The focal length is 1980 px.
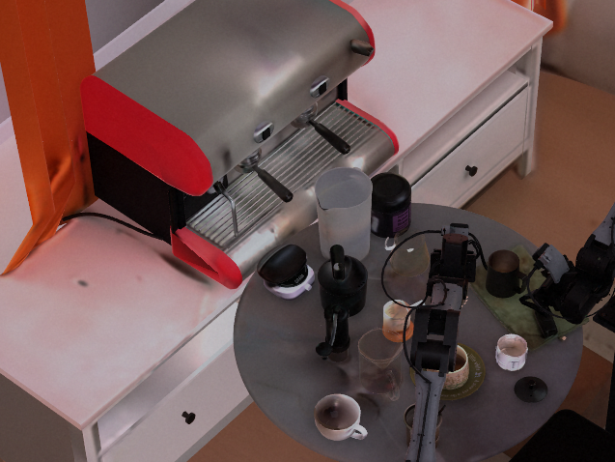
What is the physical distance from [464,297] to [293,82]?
0.696 meters

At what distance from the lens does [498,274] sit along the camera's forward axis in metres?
4.519

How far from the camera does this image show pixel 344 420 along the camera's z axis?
4340 millimetres

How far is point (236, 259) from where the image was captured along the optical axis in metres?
4.644

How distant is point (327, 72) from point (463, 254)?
618 mm

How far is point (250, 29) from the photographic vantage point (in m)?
4.709

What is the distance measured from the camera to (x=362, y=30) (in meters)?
4.743

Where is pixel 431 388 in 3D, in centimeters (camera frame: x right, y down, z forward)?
(25.4, 32.2, 406.3)

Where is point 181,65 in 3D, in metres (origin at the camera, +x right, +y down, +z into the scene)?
(-0.295, -0.387, 4.626)

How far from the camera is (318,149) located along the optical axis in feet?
16.004

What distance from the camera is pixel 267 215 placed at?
15.497 feet

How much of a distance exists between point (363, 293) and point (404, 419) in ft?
1.290

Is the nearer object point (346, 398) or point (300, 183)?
point (346, 398)

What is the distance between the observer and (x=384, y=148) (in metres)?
4.910

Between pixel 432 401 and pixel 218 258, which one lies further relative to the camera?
pixel 218 258

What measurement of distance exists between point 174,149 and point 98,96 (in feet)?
0.806

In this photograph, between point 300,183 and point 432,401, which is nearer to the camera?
point 432,401
